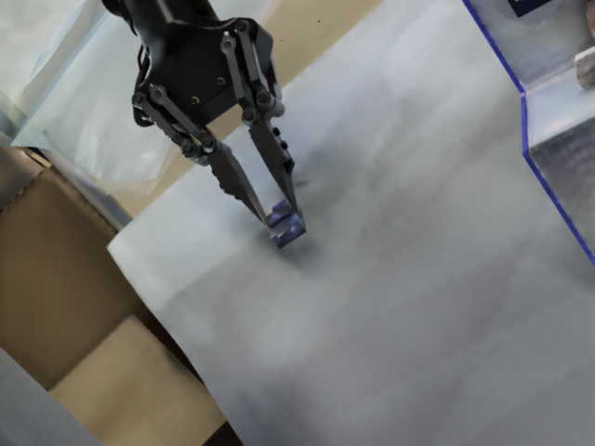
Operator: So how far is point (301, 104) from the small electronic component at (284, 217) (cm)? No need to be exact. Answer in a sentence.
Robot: They're about 20 centimeters apart.
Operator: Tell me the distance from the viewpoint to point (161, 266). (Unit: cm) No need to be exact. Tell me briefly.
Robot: Approximately 85 centimeters.
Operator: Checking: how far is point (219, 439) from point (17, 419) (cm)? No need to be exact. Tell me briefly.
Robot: About 59 centimeters, straight-line.
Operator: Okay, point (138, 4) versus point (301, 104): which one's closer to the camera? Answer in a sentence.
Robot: The nearer one is point (138, 4).
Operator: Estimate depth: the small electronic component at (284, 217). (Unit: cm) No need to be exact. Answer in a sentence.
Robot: The depth is 73 centimeters.
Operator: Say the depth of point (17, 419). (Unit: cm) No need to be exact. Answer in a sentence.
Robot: The depth is 42 centimeters.
